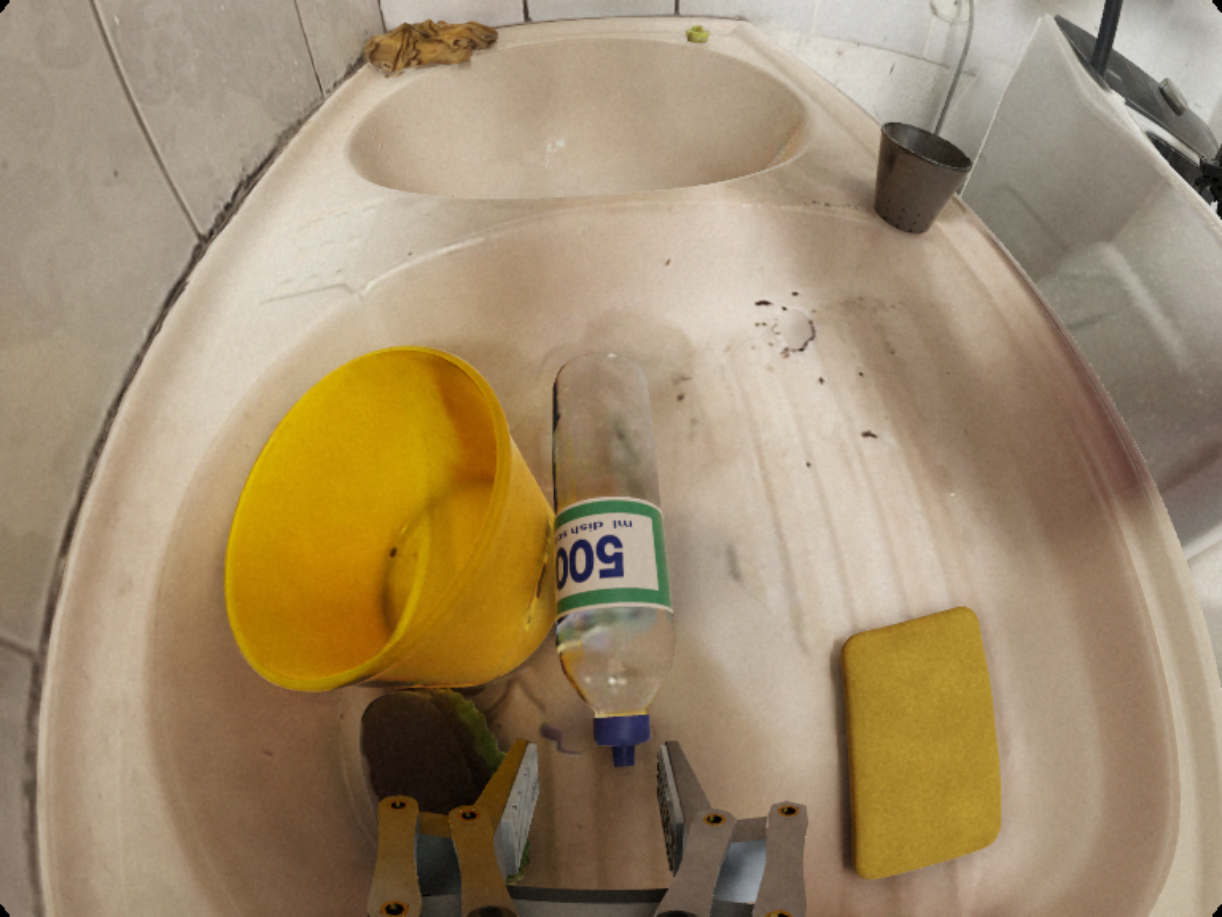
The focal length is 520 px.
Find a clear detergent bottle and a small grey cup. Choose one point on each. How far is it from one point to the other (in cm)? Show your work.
Clear detergent bottle: pixel (616, 612), depth ~ 20.4 cm
Small grey cup: pixel (901, 183), depth ~ 25.4 cm
Difference in the image plane ~ 29.0 cm
Depth difference = 25.4 - 20.4 = 5.0 cm
Total distance = sqrt(difference in the image plane**2 + depth difference**2) = sqrt(29.0**2 + 5.0**2) = 29.4 cm
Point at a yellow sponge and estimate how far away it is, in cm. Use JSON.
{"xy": [896, 825], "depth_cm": 15.7}
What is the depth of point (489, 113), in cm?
55.8
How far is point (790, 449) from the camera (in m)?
0.272
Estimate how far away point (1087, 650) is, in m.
0.167
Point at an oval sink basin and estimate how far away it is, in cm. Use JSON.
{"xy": [506, 102], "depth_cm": 56.2}
